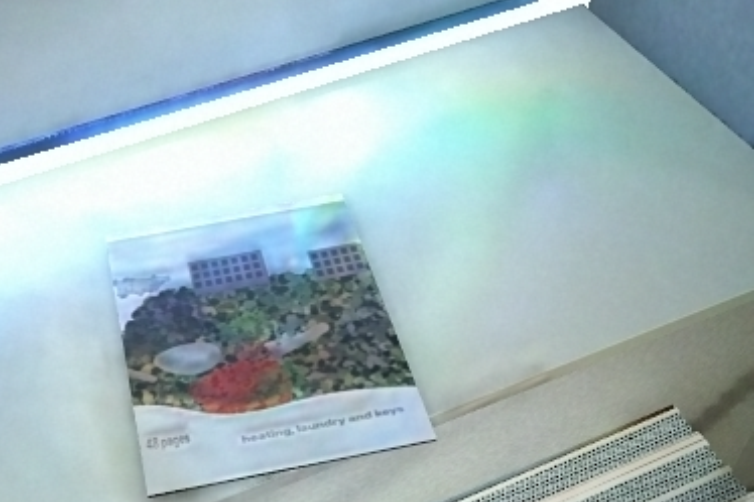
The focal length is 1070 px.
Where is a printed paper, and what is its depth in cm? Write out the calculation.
Position in the image: (216, 337)
Edge pixels: (127, 366), (388, 315)
Apparent span = sqrt((388 - 127)**2 + (366 - 315)**2) = 266 px
Physical span ~ 21.8 cm
Depth = focal length * physical span / apparent span = 1070 * 21.8 / 266 = 87.7 cm
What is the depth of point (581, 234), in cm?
93.6
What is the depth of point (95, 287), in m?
0.927
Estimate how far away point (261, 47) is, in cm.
102.1
